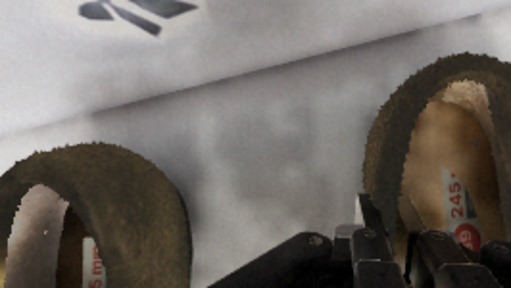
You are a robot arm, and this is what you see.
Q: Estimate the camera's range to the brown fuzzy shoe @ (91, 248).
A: about 19 cm
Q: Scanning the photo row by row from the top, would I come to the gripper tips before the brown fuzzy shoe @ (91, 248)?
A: yes
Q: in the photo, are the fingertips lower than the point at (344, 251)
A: no
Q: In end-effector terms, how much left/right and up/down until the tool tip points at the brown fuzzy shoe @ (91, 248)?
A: left: 15 cm, down: 3 cm
